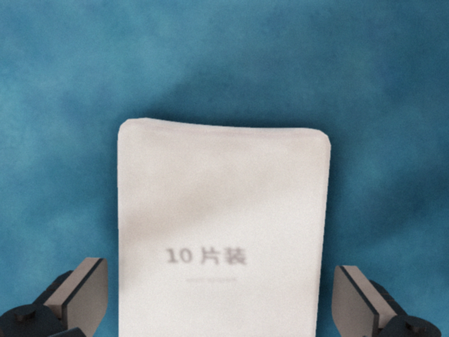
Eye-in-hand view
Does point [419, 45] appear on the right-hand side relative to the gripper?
Yep
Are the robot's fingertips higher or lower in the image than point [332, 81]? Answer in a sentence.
In the image, the robot's fingertips appear lower than point [332, 81].
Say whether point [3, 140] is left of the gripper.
Yep
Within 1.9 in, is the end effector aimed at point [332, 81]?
Nope
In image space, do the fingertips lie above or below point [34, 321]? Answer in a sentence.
In the image, the fingertips are above point [34, 321].
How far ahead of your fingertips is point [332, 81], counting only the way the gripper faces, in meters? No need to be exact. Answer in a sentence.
Counting only the direction the gripper points, point [332, 81] is ahead of the jaw tips by 0.02 m.
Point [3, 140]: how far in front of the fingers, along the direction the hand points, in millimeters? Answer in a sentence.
Along where the gripper points, the separation between its tips and point [3, 140] is 18 mm.
